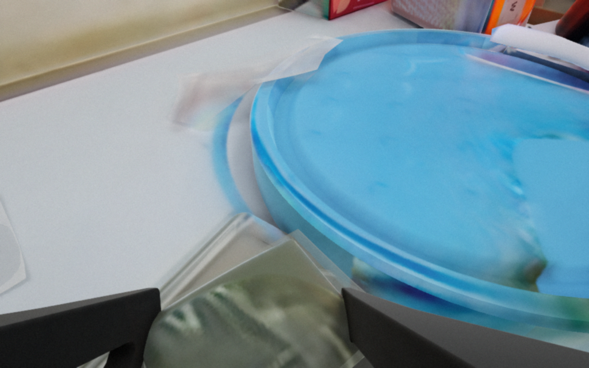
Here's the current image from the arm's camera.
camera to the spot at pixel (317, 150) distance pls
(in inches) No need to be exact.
9
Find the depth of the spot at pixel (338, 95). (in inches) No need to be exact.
11
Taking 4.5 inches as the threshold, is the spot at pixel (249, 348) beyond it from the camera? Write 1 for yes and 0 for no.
0
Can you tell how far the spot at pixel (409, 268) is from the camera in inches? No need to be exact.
6
